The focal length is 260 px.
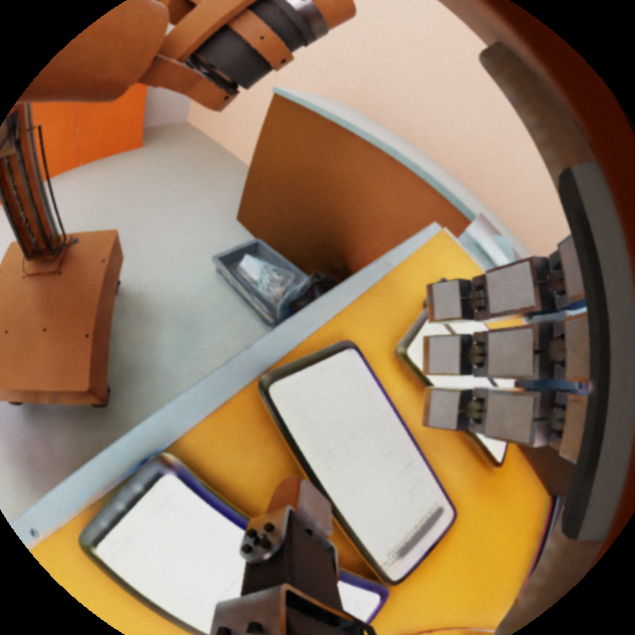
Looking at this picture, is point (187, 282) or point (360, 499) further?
point (187, 282)

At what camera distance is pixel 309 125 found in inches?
33.44

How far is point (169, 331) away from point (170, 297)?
6.91 inches

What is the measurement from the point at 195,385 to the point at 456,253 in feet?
1.433

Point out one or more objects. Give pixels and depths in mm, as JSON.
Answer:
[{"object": "bag", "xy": [266, 279], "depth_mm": 1055}, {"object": "phone", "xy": [370, 433], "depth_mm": 151}]

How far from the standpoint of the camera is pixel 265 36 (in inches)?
3.65

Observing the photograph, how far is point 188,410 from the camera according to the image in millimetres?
125

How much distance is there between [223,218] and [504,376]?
1.609 metres

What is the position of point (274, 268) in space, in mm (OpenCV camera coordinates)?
(-184, -209, 1066)

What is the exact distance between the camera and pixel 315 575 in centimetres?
5.4

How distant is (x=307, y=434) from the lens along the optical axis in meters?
0.137

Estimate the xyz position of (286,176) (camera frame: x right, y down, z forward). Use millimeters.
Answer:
(-145, -658, 1060)

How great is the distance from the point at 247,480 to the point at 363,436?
76 millimetres

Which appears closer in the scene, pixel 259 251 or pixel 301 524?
pixel 301 524

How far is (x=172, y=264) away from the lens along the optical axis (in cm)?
111.9

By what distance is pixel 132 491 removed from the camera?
0.081 metres

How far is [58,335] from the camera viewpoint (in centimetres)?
47.3

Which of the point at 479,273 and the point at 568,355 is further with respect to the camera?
the point at 479,273
